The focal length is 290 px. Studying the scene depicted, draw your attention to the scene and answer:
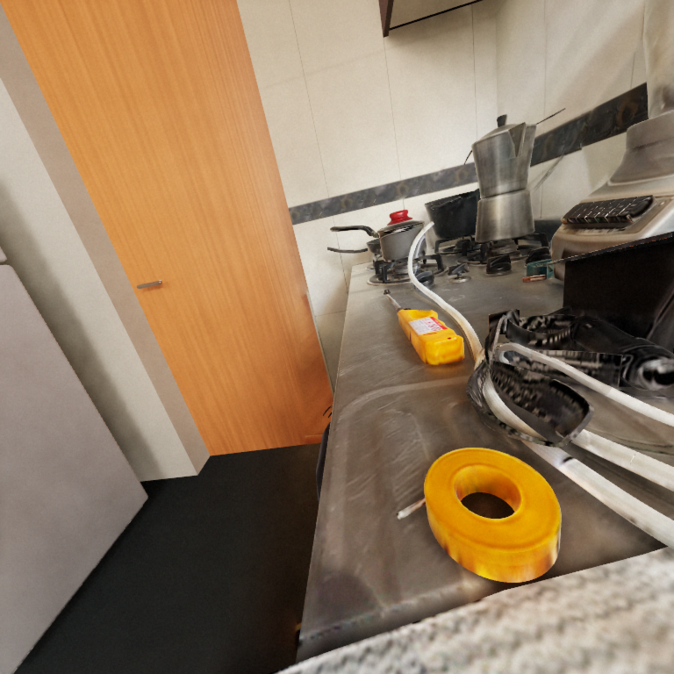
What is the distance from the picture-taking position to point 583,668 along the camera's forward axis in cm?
8.5

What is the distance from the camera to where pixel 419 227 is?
2.074ft

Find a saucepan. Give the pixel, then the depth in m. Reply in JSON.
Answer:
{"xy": [402, 240], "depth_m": 0.637}

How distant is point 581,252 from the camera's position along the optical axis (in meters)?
0.34

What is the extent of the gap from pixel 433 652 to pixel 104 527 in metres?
1.60

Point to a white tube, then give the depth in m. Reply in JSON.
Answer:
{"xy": [649, 470], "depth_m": 0.126}

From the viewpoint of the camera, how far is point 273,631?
33.60 inches

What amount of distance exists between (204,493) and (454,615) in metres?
1.63

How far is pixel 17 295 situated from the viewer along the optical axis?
1.01 metres

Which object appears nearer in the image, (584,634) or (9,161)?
(584,634)

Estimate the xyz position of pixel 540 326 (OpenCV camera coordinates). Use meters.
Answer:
(0.184, -0.009, 0.261)

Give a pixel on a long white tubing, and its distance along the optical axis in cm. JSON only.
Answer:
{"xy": [593, 486], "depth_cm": 12.3}

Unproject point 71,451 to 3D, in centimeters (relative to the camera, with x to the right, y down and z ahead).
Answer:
(-101.4, 43.7, 109.9)

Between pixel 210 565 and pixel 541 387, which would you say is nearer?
pixel 541 387

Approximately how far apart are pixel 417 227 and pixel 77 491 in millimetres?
1503

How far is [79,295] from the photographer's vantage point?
1.22 m

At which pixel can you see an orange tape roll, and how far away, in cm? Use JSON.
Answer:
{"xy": [488, 553], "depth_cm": 10.6}

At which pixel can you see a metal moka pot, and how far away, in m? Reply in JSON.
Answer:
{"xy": [495, 172], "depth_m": 0.592}

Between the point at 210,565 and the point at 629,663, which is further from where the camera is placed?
the point at 210,565

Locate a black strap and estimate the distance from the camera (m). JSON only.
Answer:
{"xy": [555, 412], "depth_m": 0.157}

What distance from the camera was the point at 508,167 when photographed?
22.78 inches

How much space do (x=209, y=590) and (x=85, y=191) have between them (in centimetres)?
160.4

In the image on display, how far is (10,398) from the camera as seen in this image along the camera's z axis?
95.0 centimetres
